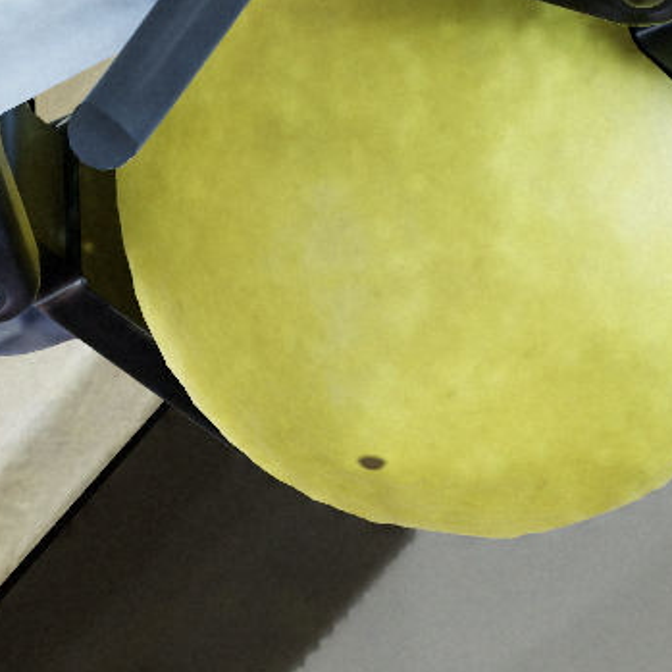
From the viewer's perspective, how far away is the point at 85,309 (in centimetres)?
54.2

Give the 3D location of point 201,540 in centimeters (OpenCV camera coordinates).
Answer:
(-2.5, 3.8, 104.8)

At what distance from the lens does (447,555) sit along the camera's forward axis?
100.9 centimetres

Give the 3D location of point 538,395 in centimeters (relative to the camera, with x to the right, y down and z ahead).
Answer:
(1.9, 0.5, 51.5)

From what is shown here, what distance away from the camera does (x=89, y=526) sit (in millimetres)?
1067

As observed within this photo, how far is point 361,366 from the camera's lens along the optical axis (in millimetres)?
513

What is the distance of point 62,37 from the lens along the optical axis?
1.208 ft

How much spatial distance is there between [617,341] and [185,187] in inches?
1.68

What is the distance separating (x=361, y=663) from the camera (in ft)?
3.316

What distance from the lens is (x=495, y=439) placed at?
51.8 centimetres

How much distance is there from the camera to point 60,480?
2.928 ft

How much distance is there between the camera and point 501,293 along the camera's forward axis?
50.9 centimetres

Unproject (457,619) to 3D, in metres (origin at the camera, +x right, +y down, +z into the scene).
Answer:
(0.022, 0.051, 1.001)

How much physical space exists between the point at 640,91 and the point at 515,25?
0.013 metres
